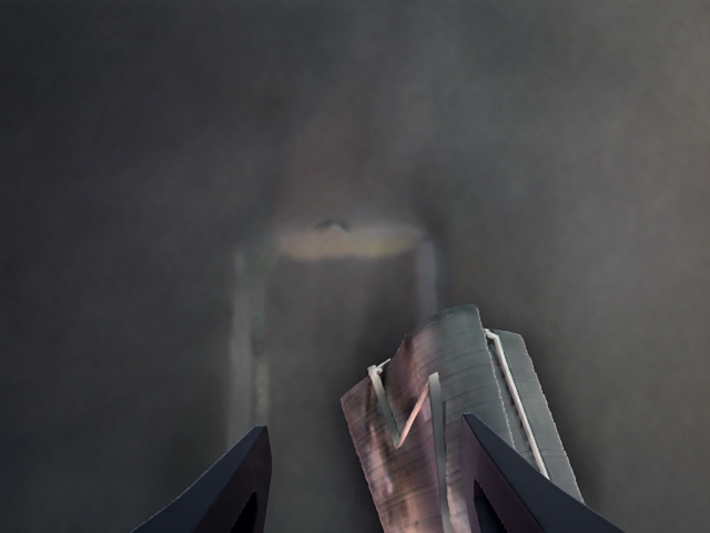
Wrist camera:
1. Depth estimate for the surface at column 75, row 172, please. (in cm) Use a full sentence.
The z-distance from the camera to the surface at column 75, row 172 is 20.0 cm.
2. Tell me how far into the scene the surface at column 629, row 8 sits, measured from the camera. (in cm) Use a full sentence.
The surface at column 629, row 8 appears at a camera distance of 20.9 cm.
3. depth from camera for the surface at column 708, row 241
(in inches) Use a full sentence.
Looking through the camera, the surface at column 708, row 241 is about 7.2 in away.
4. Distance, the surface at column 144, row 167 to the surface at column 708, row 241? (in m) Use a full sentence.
The surface at column 708, row 241 lies at a distance from the surface at column 144, row 167 of about 0.252 m.
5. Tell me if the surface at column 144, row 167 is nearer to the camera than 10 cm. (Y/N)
N
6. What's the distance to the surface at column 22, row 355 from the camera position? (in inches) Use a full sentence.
Measured from the camera, the surface at column 22, row 355 is 7.2 in away.
